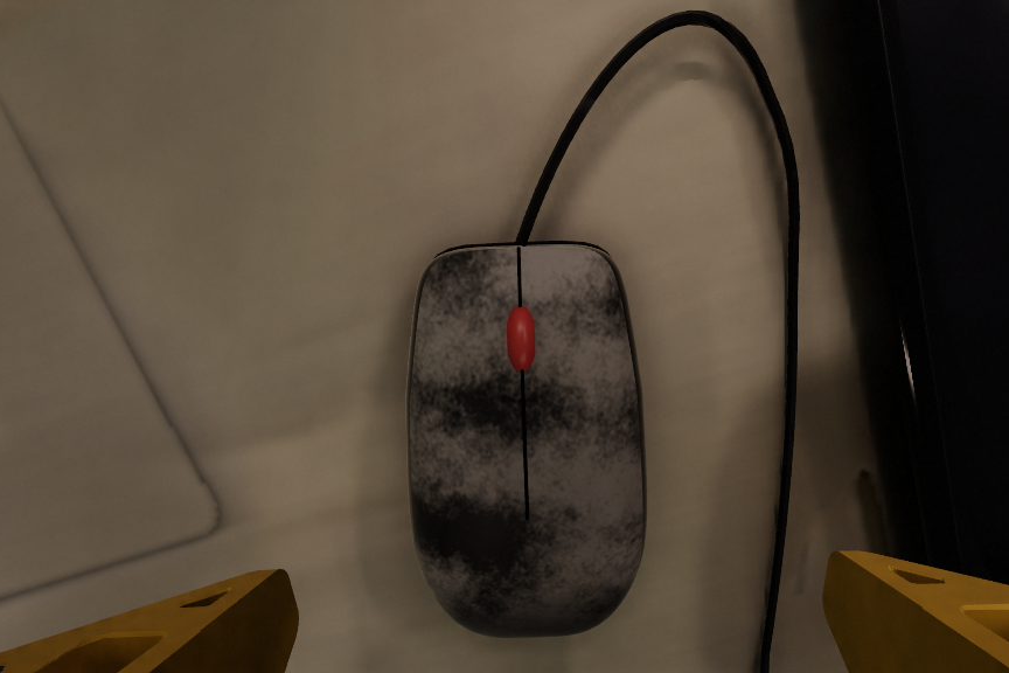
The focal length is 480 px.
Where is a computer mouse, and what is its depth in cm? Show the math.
Location: (520, 400)
Opposite edges: (406, 444), (644, 435)
Size in the image = √((644 - 406)² + (444 - 435)²) = 238 px
True size ≈ 5.3 cm
Distance from the camera = focal length · true size / size in the image = 480 · 5.3 / 238 = 10.7 cm
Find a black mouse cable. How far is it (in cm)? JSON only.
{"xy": [625, 54], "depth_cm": 10.7}
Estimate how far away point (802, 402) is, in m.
0.136
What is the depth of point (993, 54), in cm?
11.4
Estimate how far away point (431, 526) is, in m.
0.105
